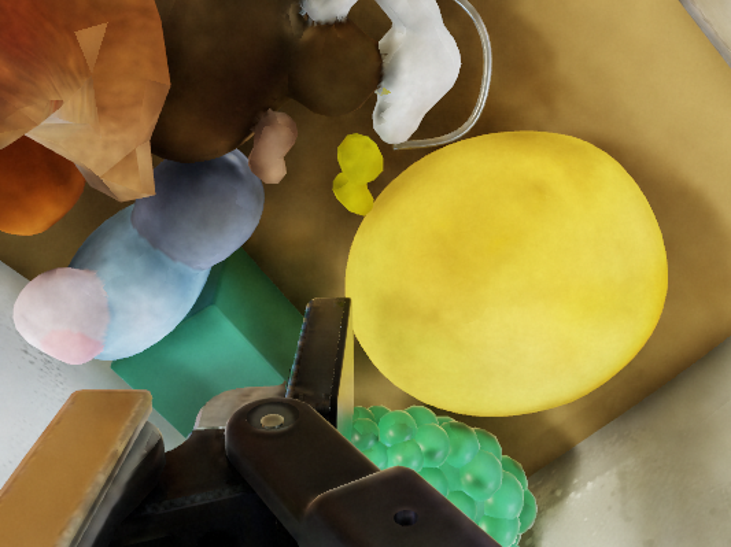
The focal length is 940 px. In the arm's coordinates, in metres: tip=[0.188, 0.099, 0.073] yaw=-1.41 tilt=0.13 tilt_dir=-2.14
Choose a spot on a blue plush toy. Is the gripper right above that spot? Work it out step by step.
Blue plush toy: pixel (141, 278)
Going straight down, the gripper lands at: (499, 203)
Offset right in the image ≈ -0.075 m
Offset up in the image ≈ 0.003 m
Image right, in the arm's axes = (cos(yaw), sin(yaw)) = (cos(-1.41), sin(-1.41)) = (0.160, -0.987)
Image up, in the arm's axes = (-sin(yaw), cos(yaw)) = (0.987, 0.160)
Move = offset right · image right + offset up · image up = -0.075 · (0.160, -0.987) + 0.003 · (0.987, 0.160) = (-0.009, 0.075) m
Target = tip + move = (0.188, 0.099) + (-0.009, 0.075) = (0.179, 0.174) m
Length of the move = √((-0.009)² + 0.075²) = 0.076 m
Lined up (within 0.02 m)? 0.076 ≥ 0.02, so no
